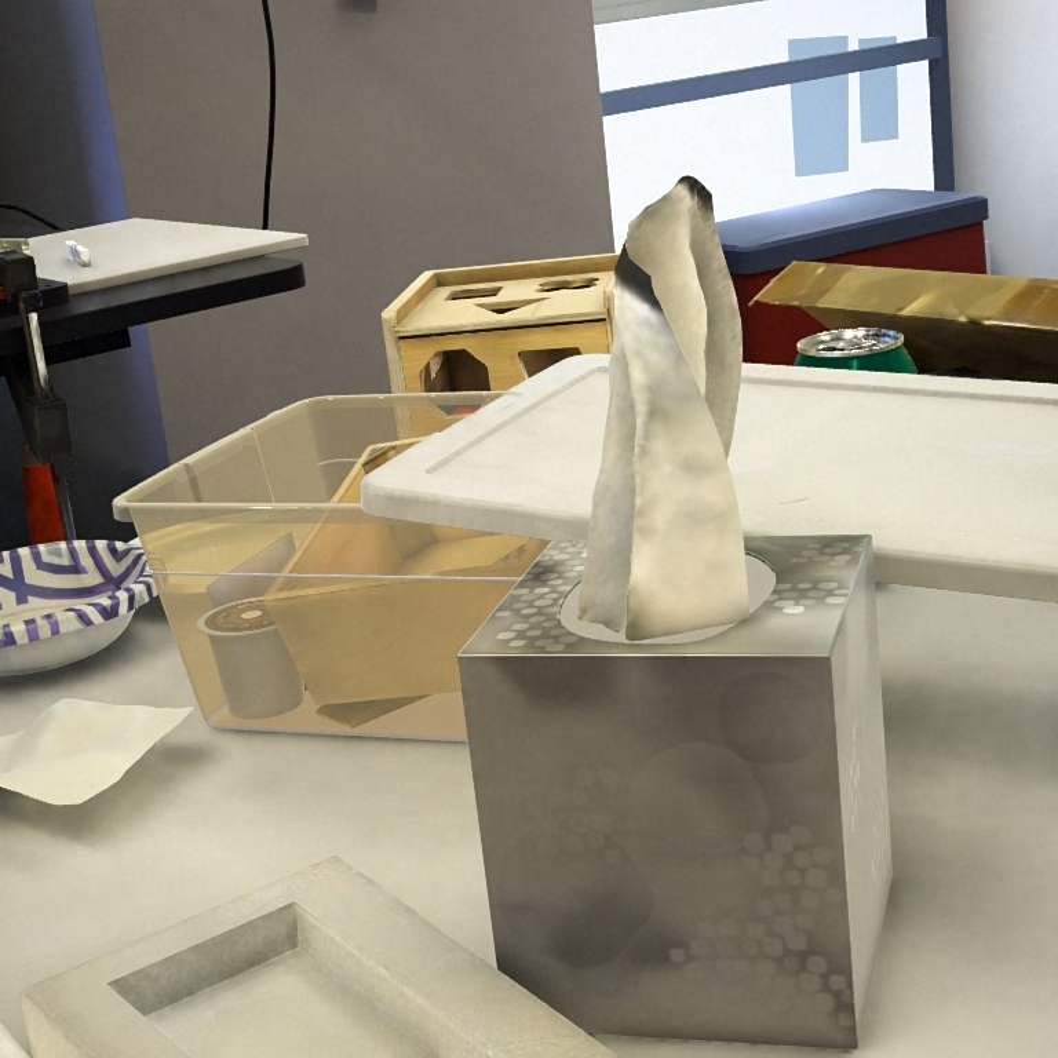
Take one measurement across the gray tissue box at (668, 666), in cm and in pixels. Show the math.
Real span: about 25.6 cm
Opposite edges: (641, 212), (691, 1039)
Span in pixels = sqrt((691 - 641)^2 + (1039 - 212)^2) = 829 px
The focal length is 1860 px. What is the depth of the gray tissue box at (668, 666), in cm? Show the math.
Depth = focal length * real span / span in pixels = 1860 * 25.6 / 829 = 57.4 cm
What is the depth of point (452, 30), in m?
2.39
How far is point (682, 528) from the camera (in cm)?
55.6
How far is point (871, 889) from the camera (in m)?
0.60
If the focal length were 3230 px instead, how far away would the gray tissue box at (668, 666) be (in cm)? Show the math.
Depth = focal length * real span / span in pixels = 3230 * 25.6 / 829 = 99.7 cm
